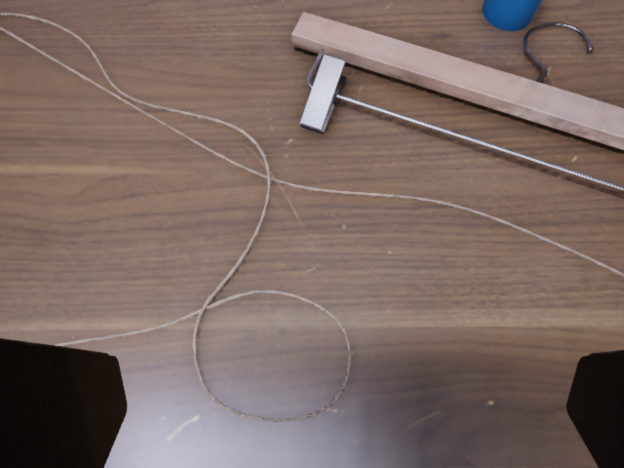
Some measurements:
Depth of the thin thread at column 225, row 408 from the viewer?

Approx. 30.2 centimetres.

Measure the thin thread at column 225, row 408 to the spot at pixel column 405, row 33, straight line.

Approx. 29.8 centimetres.

Is the spot at pixel column 582, row 141 more in the foreground than the spot at pixel column 109, row 338?

No.

dist the spot at pixel column 495, row 52 to the spot at pixel column 143, row 196?

Approx. 27.8 centimetres.

How far is the spot at pixel column 495, row 52 from where the picture was taken?

Approx. 40.2 centimetres.

Say whether the spot at pixel column 150, row 44 is located less than 57 centimetres from the camera that shot this.

Yes.

